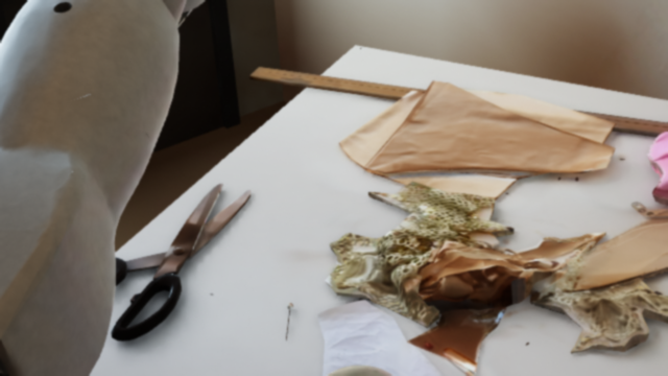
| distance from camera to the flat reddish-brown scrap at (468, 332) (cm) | 88.1 |
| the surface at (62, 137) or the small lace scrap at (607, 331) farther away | small lace scrap at (607, 331) |
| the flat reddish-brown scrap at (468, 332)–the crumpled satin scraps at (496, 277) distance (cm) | 5.5 |
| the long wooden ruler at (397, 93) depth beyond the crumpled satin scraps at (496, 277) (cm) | 33.6 |
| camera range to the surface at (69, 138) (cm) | 55.1 |
